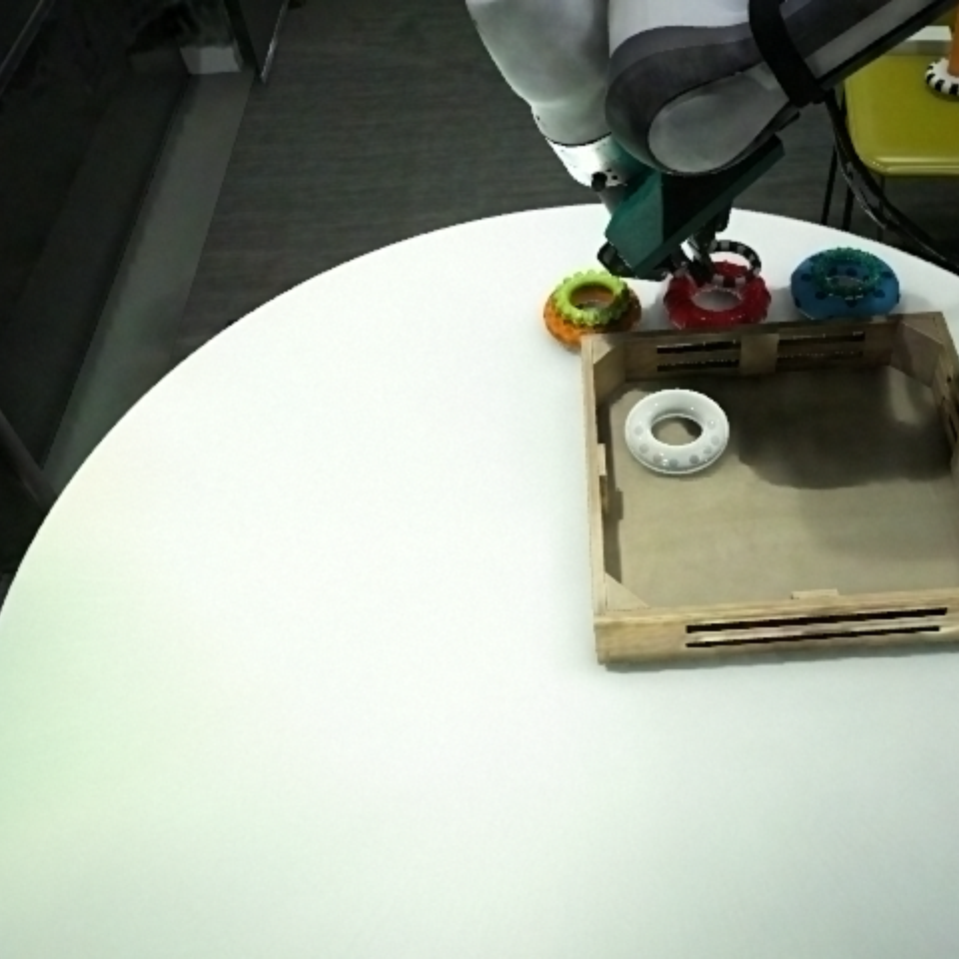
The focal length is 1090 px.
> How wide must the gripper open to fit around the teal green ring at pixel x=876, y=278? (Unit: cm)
6.3 cm
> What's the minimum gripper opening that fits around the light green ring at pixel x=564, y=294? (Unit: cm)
6.7 cm
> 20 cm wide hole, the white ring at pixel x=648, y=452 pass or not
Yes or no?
yes
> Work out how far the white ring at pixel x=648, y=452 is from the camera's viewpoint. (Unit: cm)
85.5 cm
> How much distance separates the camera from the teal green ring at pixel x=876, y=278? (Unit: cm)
95.8 cm
